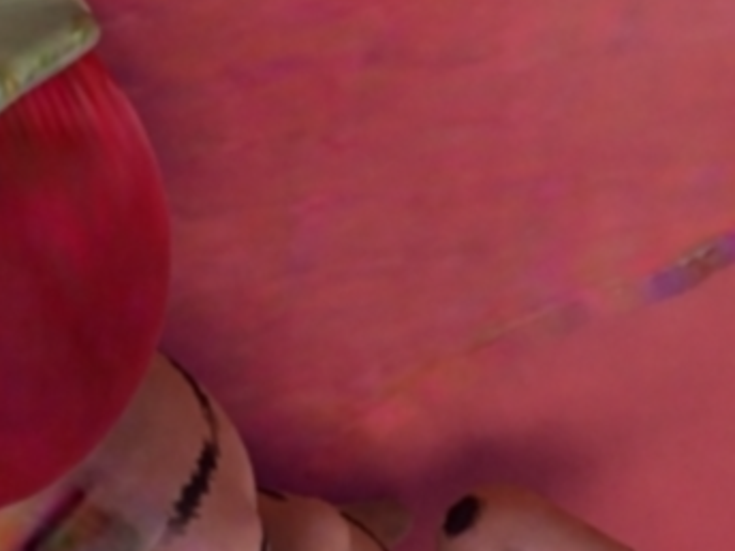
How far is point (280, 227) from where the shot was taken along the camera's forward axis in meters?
0.191

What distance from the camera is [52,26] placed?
5.00 inches

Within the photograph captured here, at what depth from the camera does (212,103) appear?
0.180m

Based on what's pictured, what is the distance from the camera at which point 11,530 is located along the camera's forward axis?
7.00 inches

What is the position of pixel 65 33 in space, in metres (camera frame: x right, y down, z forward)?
(-0.021, -0.017, 0.127)

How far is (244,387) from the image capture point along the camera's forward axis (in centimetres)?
20.4

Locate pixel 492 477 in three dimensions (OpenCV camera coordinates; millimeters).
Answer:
(14, 23, 218)

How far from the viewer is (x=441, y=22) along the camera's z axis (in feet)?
0.584

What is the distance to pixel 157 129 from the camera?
0.181 meters

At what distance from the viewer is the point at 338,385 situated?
0.206 m

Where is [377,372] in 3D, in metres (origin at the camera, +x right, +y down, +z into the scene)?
(0.001, 0.010, 0.205)

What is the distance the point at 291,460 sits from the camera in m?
0.212
